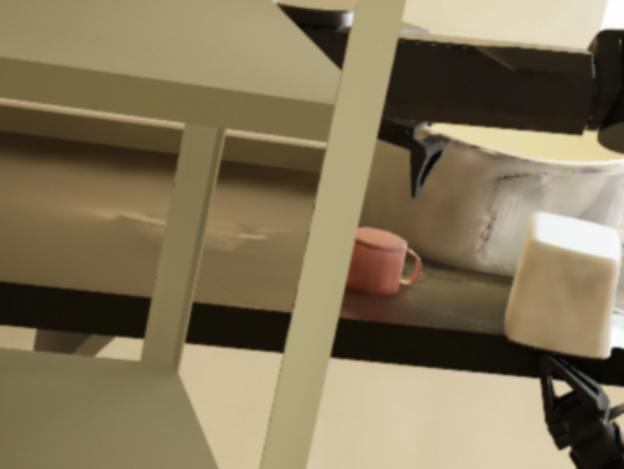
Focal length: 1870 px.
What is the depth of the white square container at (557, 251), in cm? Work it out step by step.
Real span: about 12.6 cm
Edges: (514, 276), (614, 296)
Span in the image = sqrt((614 - 514)^2 + (296 - 276)^2) = 102 px
Distance from the camera = focal length * real span / span in the image = 1870 * 12.6 / 102 = 231.0 cm
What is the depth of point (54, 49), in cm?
115.2
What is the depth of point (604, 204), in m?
2.515
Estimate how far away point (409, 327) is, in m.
2.234
